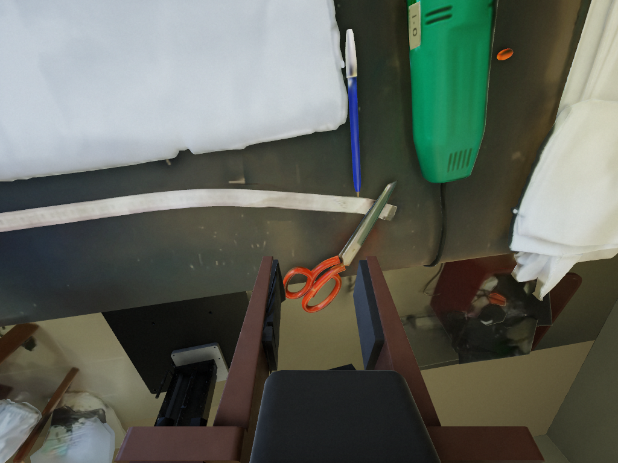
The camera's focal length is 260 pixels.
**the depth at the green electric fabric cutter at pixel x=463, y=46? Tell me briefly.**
Close to 20.2 cm.

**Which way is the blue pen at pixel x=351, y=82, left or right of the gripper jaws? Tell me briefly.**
The answer is right.

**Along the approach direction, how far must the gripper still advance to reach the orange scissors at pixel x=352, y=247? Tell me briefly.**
Something like 14.8 cm.

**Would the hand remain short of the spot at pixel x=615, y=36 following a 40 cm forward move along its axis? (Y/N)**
N

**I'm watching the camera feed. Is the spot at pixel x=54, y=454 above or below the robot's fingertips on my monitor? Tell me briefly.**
In the photo, the spot at pixel x=54, y=454 is below the robot's fingertips.

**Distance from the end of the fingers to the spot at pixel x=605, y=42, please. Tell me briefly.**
My estimate: 36.5 cm.

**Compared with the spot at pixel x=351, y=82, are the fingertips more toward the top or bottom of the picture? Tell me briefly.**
The fingertips are closer to the bottom edge than the spot at pixel x=351, y=82.

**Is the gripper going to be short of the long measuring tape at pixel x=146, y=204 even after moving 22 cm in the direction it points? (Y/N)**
N

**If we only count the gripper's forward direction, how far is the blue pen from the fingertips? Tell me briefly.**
19.3 cm ahead.

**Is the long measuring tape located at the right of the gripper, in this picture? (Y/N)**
N

